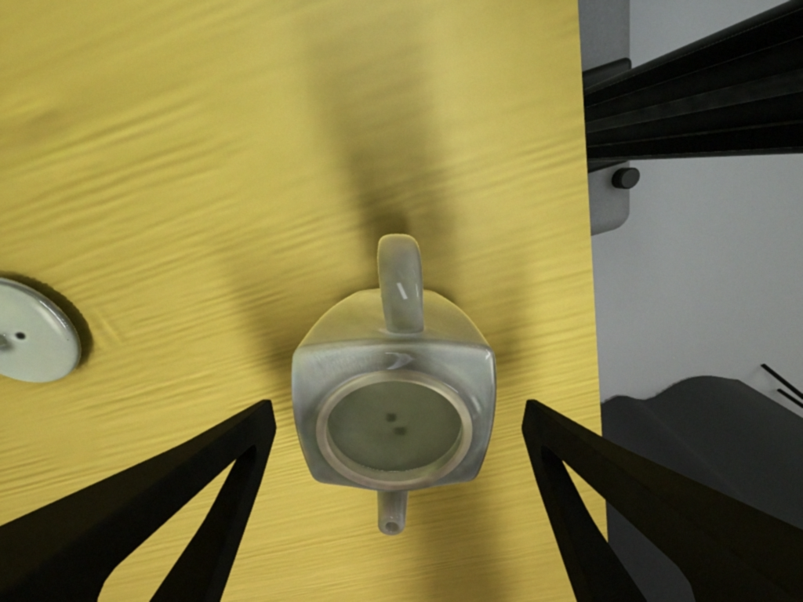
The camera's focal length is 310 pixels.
How far does the teapot located at <395, 391> sit to either side of the jaws in cm? Positive means right.
-0.2
Along the approach vector, what's the offset from the TCP to the teapot located at <395, 391> in cm?
3.6
From the hand camera, give the point at <733, 121>'s vertical offset from the gripper centerline. I need it in cm. Count up as positive.
+12.2
Depth reading at the point at <733, 121> in cm?
26.5
